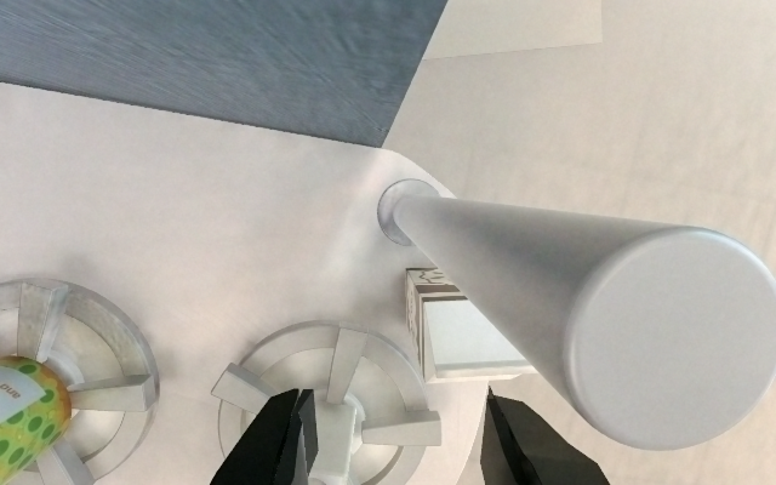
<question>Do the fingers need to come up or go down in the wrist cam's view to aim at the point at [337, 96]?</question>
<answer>Up.</answer>
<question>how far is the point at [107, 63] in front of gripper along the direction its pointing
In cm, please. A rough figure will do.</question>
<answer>About 4 cm.</answer>
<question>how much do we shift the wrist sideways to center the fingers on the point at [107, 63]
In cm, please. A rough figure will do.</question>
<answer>Left: 9 cm.</answer>
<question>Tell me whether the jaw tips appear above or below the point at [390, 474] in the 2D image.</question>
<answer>Above.</answer>
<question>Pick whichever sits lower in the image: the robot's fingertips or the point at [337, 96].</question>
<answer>The robot's fingertips.</answer>
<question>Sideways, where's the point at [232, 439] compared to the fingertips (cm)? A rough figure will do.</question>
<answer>Left: 10 cm.</answer>
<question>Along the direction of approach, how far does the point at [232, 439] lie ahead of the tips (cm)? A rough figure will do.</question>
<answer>About 9 cm.</answer>
